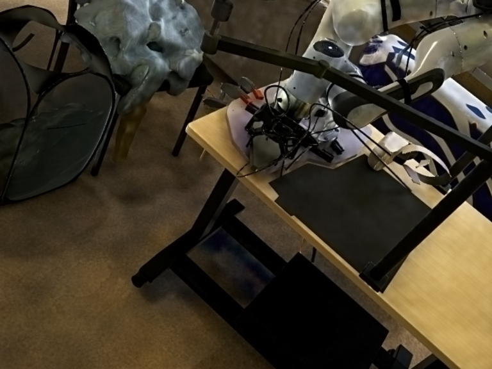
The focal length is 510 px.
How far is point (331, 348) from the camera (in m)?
1.757
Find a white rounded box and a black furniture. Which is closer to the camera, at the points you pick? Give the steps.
White rounded box: at (388, 142), depth ≈ 157.0 cm
Black furniture: at (198, 79), depth ≈ 204.5 cm
Compare the depths: 157.0 < 204.5
Closer to the camera: white rounded box
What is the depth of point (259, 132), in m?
1.311
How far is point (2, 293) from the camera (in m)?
1.616
